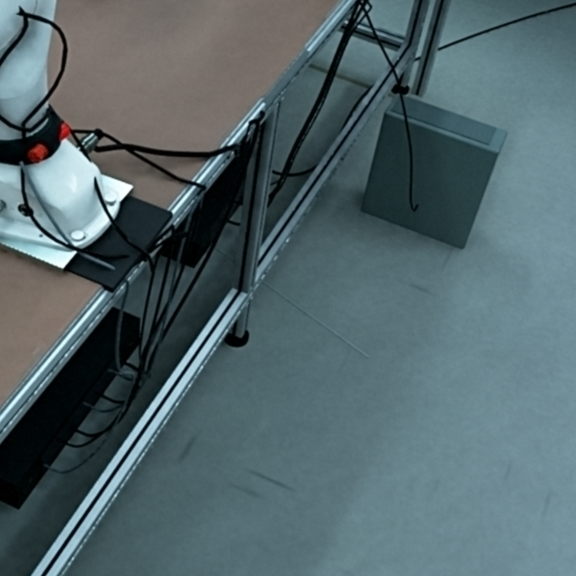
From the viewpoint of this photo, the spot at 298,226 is 7.7ft away.
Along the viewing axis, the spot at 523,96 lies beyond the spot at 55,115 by 5.9ft.
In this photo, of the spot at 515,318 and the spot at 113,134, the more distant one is the spot at 515,318.
